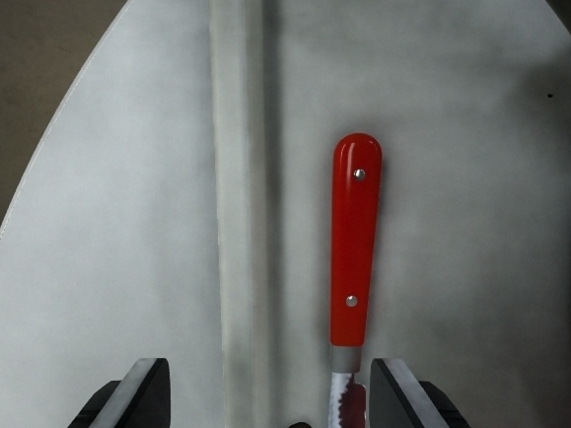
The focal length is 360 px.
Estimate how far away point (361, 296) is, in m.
0.14
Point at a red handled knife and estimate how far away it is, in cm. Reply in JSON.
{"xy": [348, 225], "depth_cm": 14.0}
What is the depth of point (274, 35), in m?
0.14
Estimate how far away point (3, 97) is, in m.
0.87
